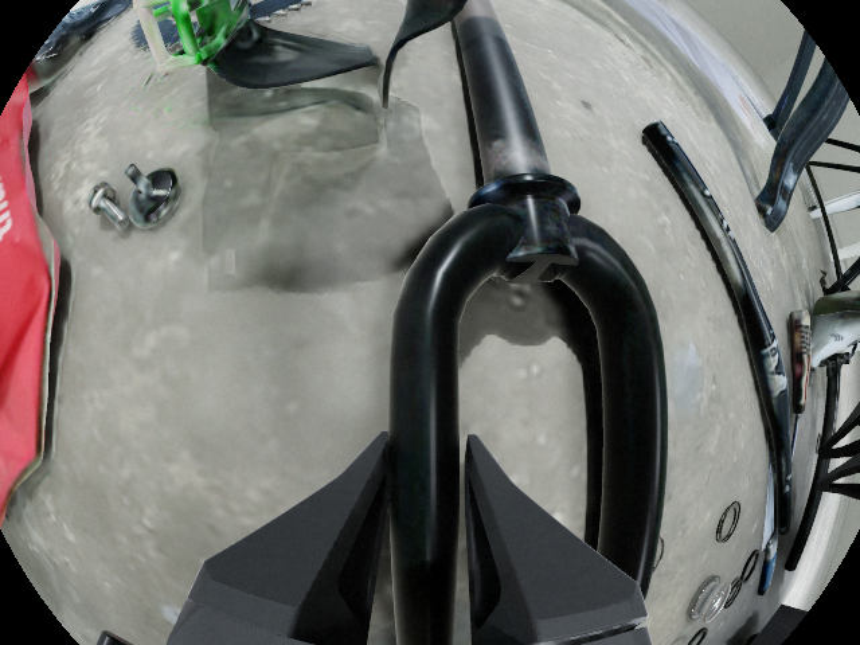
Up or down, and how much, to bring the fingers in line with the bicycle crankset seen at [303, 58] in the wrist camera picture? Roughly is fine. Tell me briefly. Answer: About 15 cm up.
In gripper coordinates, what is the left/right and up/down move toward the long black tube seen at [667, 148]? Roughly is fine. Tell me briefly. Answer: The gripper should go 18 cm right and 13 cm up.
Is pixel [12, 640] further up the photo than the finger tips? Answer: No.
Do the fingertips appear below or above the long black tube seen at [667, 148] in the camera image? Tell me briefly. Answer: In the camera image, the fingertips are below the long black tube seen at [667, 148].
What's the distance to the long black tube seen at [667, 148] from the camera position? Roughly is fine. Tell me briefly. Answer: Close to 18 cm.
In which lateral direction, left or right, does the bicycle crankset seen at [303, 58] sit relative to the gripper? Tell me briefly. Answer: From what I can see, left.
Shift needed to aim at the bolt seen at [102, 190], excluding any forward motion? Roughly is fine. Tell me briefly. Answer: Slide 16 cm left and 10 cm up.
